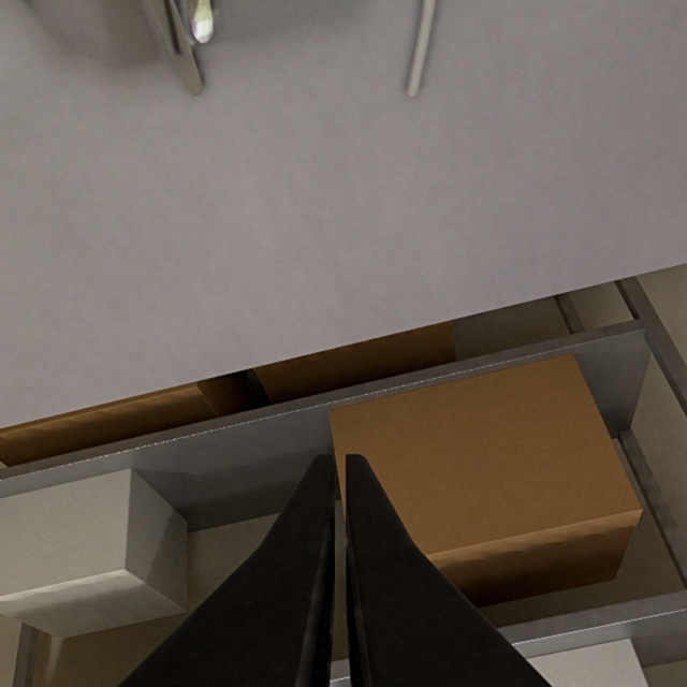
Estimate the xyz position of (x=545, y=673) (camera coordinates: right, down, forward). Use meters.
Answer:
(0.295, 0.481, 0.970)

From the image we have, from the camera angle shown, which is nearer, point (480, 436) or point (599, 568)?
point (480, 436)

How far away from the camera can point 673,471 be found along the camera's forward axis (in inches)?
55.99

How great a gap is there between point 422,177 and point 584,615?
683mm

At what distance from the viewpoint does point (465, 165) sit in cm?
53.9

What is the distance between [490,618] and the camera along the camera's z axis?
1.327m

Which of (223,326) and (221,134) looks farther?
(223,326)

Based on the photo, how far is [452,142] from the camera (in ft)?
1.702

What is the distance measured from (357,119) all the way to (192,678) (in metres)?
0.476

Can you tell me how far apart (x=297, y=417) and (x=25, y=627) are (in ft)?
2.721

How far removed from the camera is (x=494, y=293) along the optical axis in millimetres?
670

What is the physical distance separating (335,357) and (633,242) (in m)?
0.809

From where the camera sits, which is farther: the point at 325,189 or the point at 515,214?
the point at 515,214

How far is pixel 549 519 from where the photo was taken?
1019 millimetres

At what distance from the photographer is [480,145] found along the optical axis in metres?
0.525

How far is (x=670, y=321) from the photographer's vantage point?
1.638 metres

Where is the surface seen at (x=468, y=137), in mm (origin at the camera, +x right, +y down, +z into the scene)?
(97, -160, 518)

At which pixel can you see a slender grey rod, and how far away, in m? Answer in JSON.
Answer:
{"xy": [421, 35], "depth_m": 0.440}
